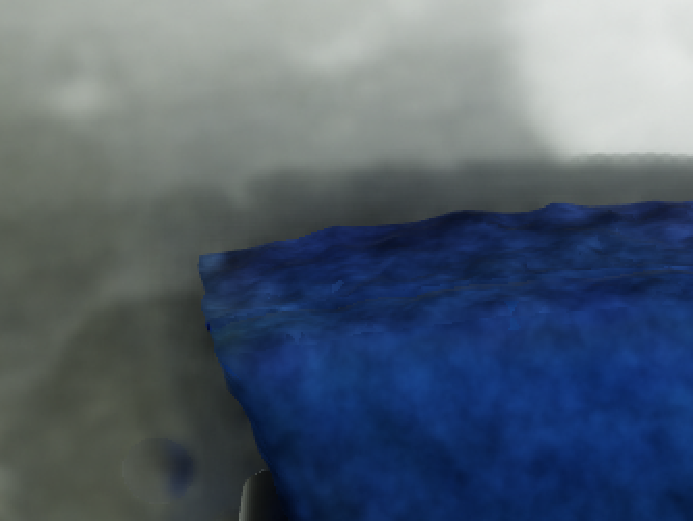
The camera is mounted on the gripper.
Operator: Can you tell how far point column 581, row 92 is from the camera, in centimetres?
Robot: 18 centimeters.
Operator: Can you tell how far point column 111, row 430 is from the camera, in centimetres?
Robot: 18 centimeters.
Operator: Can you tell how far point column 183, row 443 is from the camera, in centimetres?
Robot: 19 centimeters.
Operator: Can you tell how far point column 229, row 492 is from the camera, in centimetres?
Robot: 19 centimeters.
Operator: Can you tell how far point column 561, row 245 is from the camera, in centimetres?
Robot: 16 centimeters.
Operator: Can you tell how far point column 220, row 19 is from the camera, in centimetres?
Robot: 18 centimeters.
